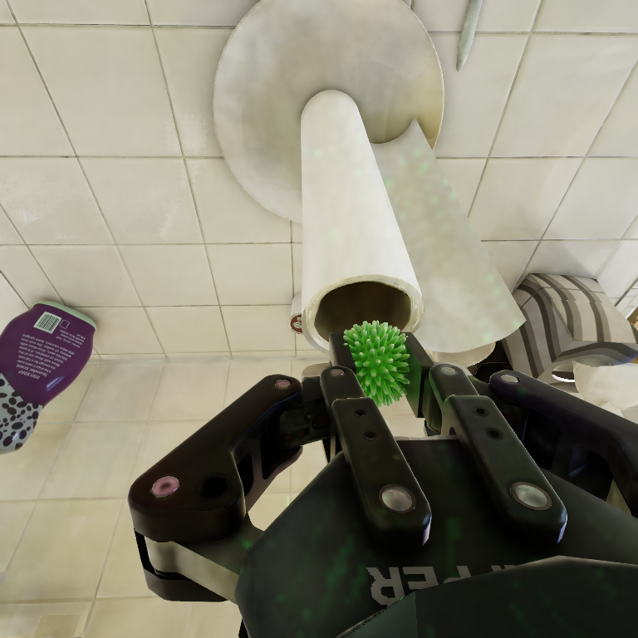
[request] Is the fingertip distance to the white paper roll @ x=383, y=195 shorter than 0.06 m? Yes or no?
[reply] No
[request] You're looking through the wrist camera. How would you move to aim straight at the white utensil in metres?
[reply] Shift it 0.116 m right and 0.202 m up.
[request] How far to go forward till I'm level with the white utensil in metres?
[reply] 0.234 m.
